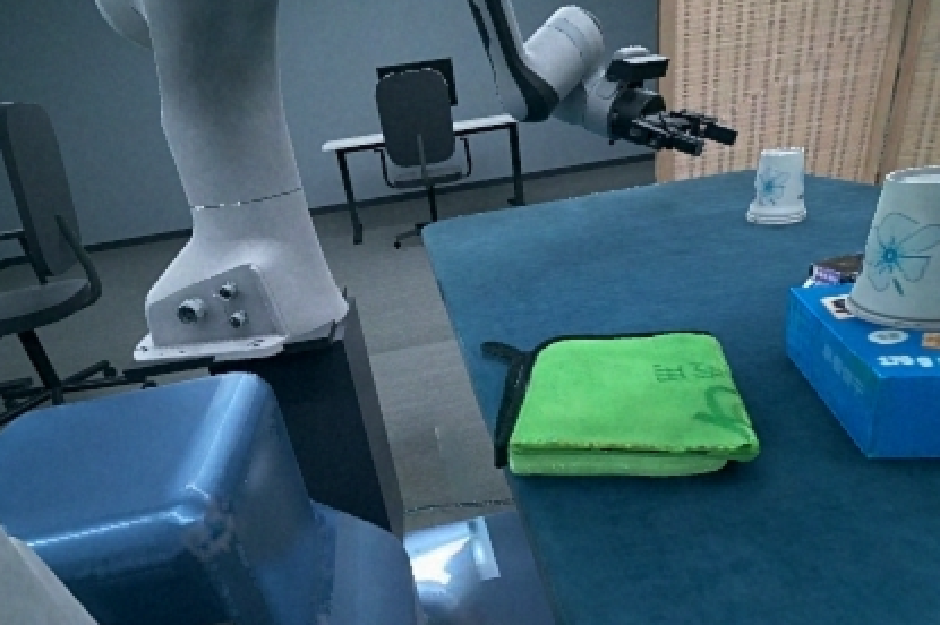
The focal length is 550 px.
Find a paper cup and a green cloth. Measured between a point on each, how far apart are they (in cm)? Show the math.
Paper cup: pixel (918, 209), depth ≈ 29.9 cm
Green cloth: pixel (667, 429), depth ≈ 30.5 cm
Offset across the image ≈ 18.2 cm
Depth offset = 30.5 − 29.9 = 0.6 cm
Total distance = √(offset across the image² + depth offset²) = √(18.2² + 0.6²) = 18.2 cm
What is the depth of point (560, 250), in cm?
74.5
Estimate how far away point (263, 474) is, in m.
0.39
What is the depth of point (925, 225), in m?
0.30
